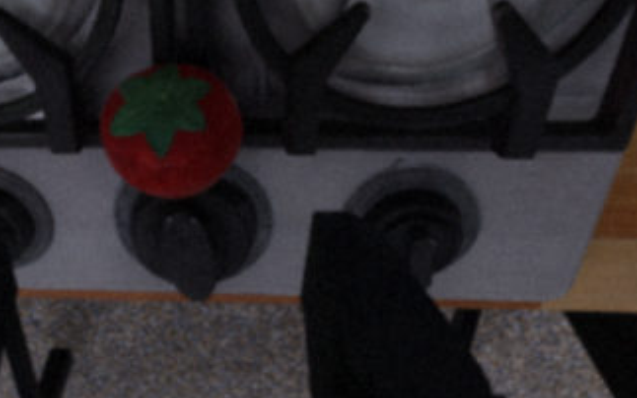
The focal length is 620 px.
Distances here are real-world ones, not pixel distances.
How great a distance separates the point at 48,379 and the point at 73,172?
882mm

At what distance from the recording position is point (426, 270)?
0.221 meters

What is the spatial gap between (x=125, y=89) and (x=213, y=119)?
0.026 metres

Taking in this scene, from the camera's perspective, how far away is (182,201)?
204mm

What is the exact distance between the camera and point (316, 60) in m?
0.178

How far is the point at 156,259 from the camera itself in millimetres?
222

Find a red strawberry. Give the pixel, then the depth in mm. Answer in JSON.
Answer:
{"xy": [166, 142], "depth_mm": 157}

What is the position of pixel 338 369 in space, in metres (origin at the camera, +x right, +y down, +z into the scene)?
(0.002, 0.023, 0.087)

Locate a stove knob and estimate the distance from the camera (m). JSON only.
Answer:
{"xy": [200, 243], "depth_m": 0.207}

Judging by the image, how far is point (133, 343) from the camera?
40.21 inches

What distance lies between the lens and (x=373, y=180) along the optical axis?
22.4 cm

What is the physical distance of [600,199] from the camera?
23.8 centimetres

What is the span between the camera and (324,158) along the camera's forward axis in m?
0.219

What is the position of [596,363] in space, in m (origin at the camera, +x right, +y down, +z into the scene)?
(0.195, 0.120, 0.507)
